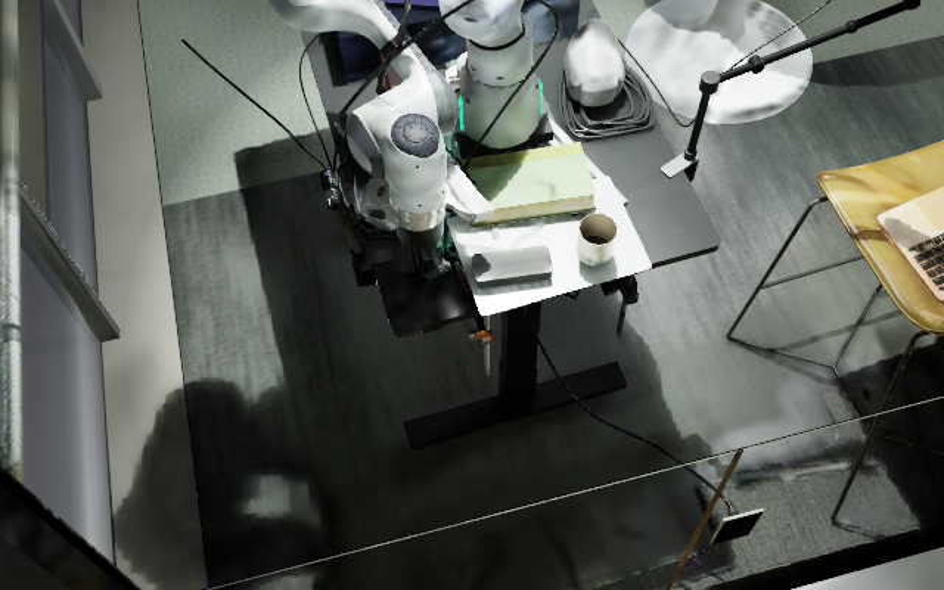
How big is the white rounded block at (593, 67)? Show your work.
Actual size ≈ 16.1 cm
Edges: (587, 20), (599, 106)
Apparent size = √((599 - 587)² + (106 - 20)²) = 87 px
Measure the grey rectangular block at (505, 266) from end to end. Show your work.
Actual size ≈ 12.9 cm
Edges: (473, 271), (551, 261)
Apparent size = √((551 - 473)² + (271 - 261)²) = 79 px
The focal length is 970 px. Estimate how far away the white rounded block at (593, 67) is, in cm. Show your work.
Depth = focal length · actual size / apparent size = 970 · 16.1 / 87 = 179.5 cm
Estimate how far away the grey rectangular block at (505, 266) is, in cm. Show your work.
Depth = focal length · actual size / apparent size = 970 · 12.9 / 79 = 158.4 cm
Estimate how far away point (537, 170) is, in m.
1.685
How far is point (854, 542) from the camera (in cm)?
235.2
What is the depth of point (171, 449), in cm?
253.2
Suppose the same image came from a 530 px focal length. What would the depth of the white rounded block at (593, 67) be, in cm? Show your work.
Depth = focal length · actual size / apparent size = 530 · 16.1 / 87 = 98.1 cm
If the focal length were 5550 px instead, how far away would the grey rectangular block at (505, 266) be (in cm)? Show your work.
Depth = focal length · actual size / apparent size = 5550 · 12.9 / 79 = 906.3 cm
